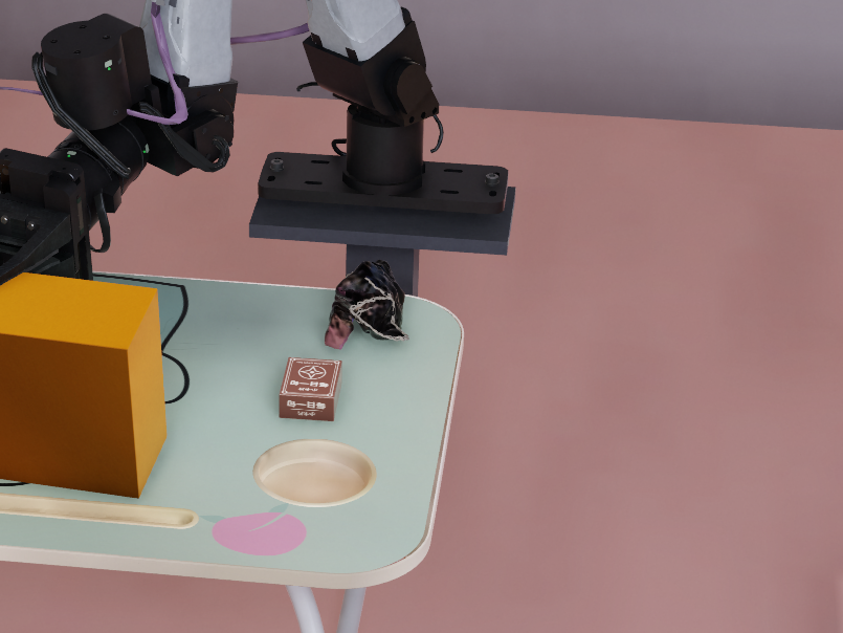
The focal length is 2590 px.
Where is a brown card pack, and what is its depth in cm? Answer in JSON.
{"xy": [300, 383], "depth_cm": 186.1}
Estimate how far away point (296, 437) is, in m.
1.834
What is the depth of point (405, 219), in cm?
211.2
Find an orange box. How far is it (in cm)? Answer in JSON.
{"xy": [28, 352], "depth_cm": 170.8}
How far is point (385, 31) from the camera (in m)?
1.995
